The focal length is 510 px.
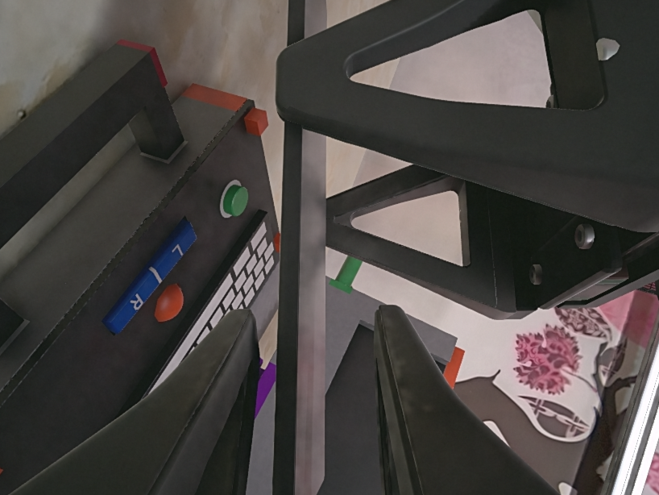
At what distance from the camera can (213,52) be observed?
0.30 m

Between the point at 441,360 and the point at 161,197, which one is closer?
the point at 161,197

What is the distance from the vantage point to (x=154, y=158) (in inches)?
9.92

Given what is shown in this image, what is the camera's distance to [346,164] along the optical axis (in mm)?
604

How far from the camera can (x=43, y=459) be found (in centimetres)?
21.1

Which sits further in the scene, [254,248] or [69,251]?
[254,248]

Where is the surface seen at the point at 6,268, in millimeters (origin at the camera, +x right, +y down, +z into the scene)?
(-134, 9, 215)

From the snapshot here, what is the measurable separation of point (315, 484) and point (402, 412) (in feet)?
0.24

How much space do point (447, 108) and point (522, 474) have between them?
0.07 metres

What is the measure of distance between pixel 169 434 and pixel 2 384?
16.1 centimetres

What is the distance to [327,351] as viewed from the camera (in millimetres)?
357

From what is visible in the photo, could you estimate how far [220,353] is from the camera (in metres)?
0.08

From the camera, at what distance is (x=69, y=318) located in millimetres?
201

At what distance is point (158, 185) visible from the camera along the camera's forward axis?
0.790 feet

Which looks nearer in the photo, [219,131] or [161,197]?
[161,197]

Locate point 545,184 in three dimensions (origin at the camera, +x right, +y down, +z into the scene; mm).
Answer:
(40, -12, 92)

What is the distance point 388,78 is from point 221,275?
451 millimetres
